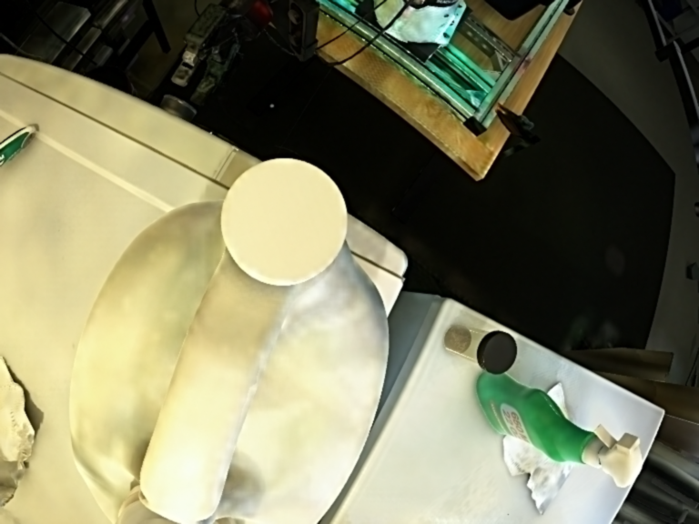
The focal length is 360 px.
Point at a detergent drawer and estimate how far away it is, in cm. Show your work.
Position in the image: (377, 243)
Edges: (366, 257), (381, 234)
Span in pixels = √((381 − 366)² + (257 − 234)²) = 27 px
Real span ≈ 2.8 cm
Distance = focal length × real span / span in pixels = 360 × 2.8 / 27 = 37.3 cm
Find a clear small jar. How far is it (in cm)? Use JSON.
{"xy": [466, 345], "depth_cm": 40.2}
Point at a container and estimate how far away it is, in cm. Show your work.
Position in the image: (276, 203)
Edges: (239, 176), (328, 265)
Span in pixels = √((328 − 239)² + (265 − 176)²) = 126 px
Real span ≈ 3.3 cm
Distance = focal length × real span / span in pixels = 360 × 3.3 / 126 = 9.4 cm
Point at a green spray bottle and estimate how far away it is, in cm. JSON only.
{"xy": [553, 437], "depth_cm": 33.3}
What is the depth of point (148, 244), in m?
0.15
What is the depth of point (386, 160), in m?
1.44
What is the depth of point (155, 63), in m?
1.27
